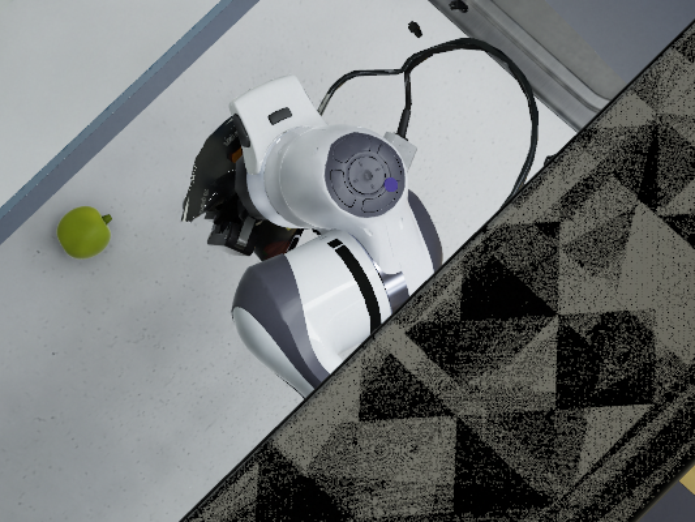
(1) Seen from the camera, which is farther off, the point at x=329, y=487 or the green fruit near x=82, y=222? Use a full sentence.
Solution: As for the point at x=329, y=487 and the green fruit near x=82, y=222, the farther away is the green fruit near x=82, y=222.
(2) Which is the more distant of the point at x=284, y=17 and the point at x=511, y=467? Use a full sentence.
Solution: Seen from the camera, of the point at x=284, y=17 and the point at x=511, y=467 the further one is the point at x=284, y=17.
(3) how far away is the point at x=68, y=196 from the camera in this shot
Use a full sentence.
Solution: The distance from the camera to the point at x=68, y=196 comes out to 3.04 m.
(4) Camera-to-point at x=556, y=120 range? Use a full sentence.
Solution: The scene depth at the point at x=556, y=120 is 3.03 m.
(5) Depth estimate for the point at x=144, y=325, please. Use a full sentence.
Solution: The point at x=144, y=325 appears at a camera distance of 2.99 m.
(6) camera to the point at x=104, y=330 distance pls
Use a full sentence.
Solution: Relative to the camera, the point at x=104, y=330 sits at a depth of 2.99 m.
